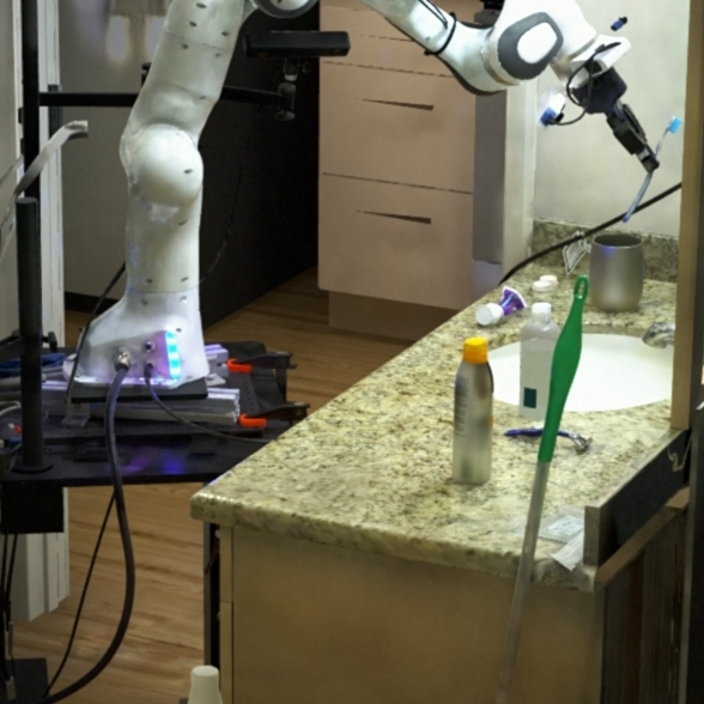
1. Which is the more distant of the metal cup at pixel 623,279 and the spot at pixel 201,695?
The metal cup at pixel 623,279
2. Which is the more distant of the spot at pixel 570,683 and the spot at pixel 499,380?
The spot at pixel 499,380
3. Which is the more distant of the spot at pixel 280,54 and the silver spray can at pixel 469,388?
The spot at pixel 280,54
